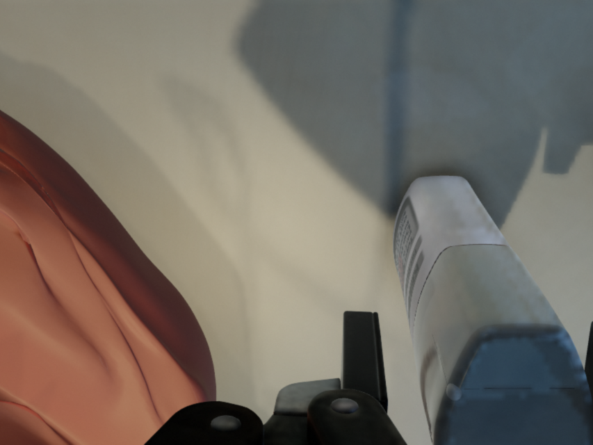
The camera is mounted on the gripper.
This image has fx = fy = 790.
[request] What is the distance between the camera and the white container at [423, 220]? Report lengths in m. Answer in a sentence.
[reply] From the lens, the white container at [423, 220] is about 0.214 meters away.
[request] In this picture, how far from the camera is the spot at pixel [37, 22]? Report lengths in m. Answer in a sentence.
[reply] From where the picture was taken, the spot at pixel [37, 22] is about 0.245 meters away.
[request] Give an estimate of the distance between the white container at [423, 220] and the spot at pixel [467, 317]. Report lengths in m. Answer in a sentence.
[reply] The Euclidean distance from the white container at [423, 220] to the spot at pixel [467, 317] measures 0.069 meters.
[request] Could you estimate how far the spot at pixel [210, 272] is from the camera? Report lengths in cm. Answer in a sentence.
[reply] The z-distance from the camera to the spot at pixel [210, 272] is 26.6 centimeters.
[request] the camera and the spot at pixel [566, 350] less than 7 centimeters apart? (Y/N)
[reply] N
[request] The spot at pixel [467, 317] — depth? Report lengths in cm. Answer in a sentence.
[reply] The distance from the camera to the spot at pixel [467, 317] is 14.7 centimeters.
